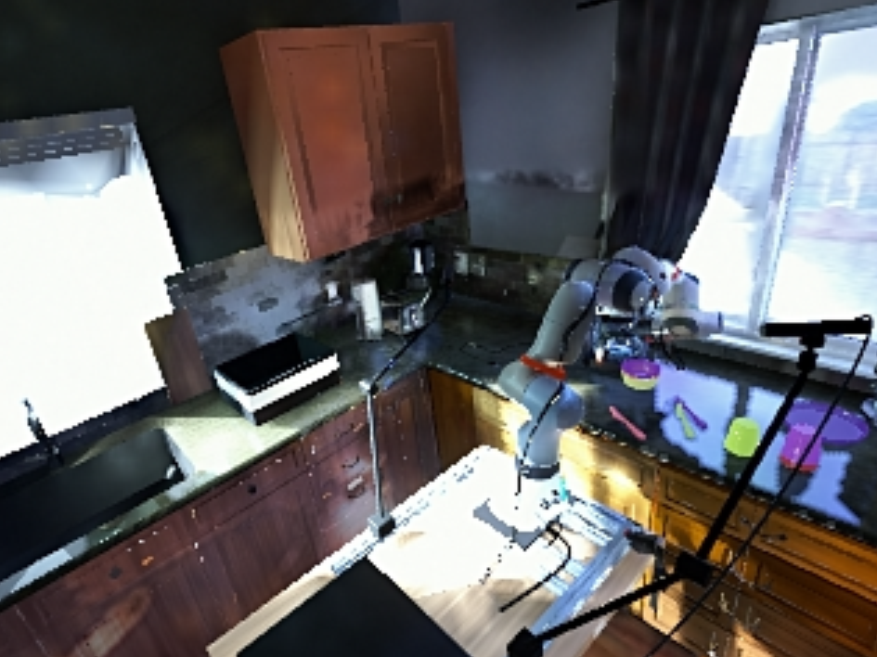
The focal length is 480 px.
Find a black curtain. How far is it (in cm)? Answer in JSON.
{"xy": [664, 171], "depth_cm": 164.9}
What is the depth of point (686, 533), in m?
1.437
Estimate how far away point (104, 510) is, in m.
1.824
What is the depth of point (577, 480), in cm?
169.9
